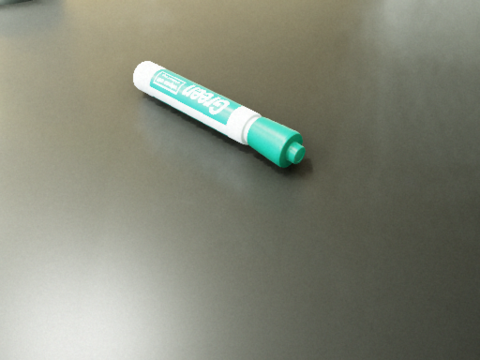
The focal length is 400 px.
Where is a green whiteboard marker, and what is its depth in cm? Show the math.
Pixel: (159, 88)
Edges: (187, 115), (201, 86)
Span in pixels = √((201 - 187)² + (115 - 86)²) = 32 px
Physical span ≈ 1.8 cm
Distance from the camera = focal length × physical span / span in pixels = 400 × 1.8 / 32 = 22.5 cm
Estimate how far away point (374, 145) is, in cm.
20.9
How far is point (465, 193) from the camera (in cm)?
18.1
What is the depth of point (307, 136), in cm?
21.6
